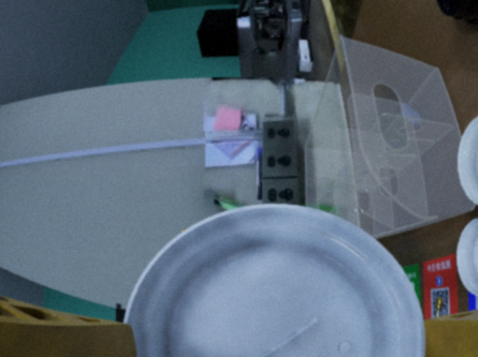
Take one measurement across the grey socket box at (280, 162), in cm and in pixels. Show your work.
Real span ≈ 8.5 cm
Edges: (262, 162), (296, 162)
Span in pixels = 296 - 262 = 34 px
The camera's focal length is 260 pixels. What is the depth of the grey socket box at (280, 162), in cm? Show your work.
Depth = focal length · real span / span in pixels = 260 · 8.5 / 34 = 65.0 cm
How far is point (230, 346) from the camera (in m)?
0.068
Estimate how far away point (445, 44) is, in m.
0.269
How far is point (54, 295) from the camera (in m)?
1.205
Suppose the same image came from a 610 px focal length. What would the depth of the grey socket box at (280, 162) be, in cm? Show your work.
Depth = focal length · real span / span in pixels = 610 · 8.5 / 34 = 152.5 cm
